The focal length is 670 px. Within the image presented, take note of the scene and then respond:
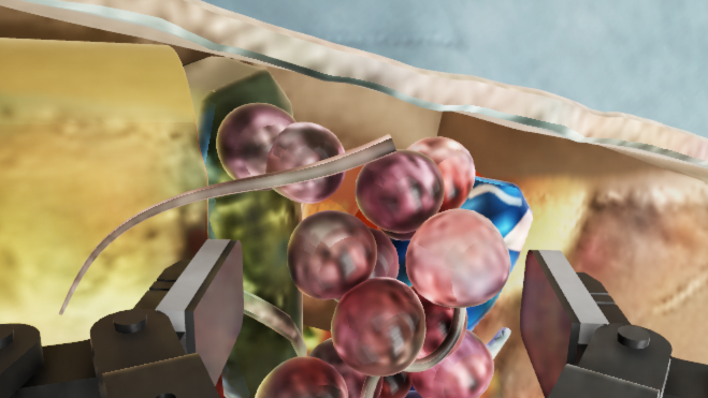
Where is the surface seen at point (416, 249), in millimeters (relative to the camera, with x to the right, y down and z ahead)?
(12, 10, 130)

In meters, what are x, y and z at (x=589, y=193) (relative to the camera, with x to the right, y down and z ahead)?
(0.078, -0.002, 0.218)

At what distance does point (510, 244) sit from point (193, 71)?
0.380 feet

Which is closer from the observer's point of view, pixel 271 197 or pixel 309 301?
pixel 271 197

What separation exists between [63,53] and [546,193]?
0.157 meters

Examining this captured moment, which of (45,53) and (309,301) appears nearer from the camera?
(45,53)

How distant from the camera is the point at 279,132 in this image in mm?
154

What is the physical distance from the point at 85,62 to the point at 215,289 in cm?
7.4

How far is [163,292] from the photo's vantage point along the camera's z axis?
5.22 inches

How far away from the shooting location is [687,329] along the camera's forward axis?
0.612 feet

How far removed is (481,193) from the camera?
0.672ft

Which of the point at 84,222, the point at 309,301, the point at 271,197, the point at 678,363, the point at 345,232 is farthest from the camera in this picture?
the point at 309,301

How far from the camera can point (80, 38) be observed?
0.734 feet

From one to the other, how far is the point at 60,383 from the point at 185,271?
0.034 metres

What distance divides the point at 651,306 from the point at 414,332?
10.2 cm

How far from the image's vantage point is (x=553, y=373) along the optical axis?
12.5 centimetres

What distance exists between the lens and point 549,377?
128mm

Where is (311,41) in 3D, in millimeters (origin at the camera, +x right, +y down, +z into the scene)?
(-6, -23, 97)

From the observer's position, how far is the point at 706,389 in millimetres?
102

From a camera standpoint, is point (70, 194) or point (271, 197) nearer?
point (70, 194)

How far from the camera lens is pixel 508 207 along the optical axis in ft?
0.691

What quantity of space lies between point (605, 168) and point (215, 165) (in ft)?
0.401

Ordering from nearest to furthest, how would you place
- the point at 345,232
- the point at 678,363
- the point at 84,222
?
the point at 678,363, the point at 345,232, the point at 84,222
